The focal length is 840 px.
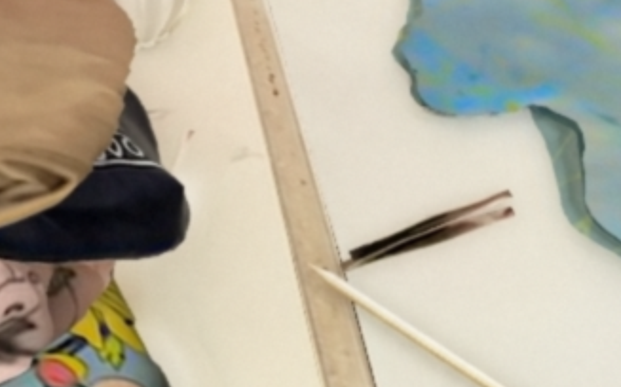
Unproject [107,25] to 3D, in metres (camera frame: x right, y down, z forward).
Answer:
(-0.081, -0.068, 0.346)

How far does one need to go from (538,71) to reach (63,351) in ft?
0.898

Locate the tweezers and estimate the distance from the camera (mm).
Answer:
(430, 234), 361 mm

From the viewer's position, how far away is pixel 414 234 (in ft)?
1.172

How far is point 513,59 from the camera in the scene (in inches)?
16.97

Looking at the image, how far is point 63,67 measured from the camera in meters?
0.298

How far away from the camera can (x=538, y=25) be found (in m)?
0.451

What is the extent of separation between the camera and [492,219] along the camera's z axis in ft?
1.211

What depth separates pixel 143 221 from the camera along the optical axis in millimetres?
285

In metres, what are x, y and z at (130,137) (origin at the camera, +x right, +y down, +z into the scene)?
(-0.066, -0.021, 0.319)

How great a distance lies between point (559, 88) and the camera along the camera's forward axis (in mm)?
420

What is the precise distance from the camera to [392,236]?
1.170 feet
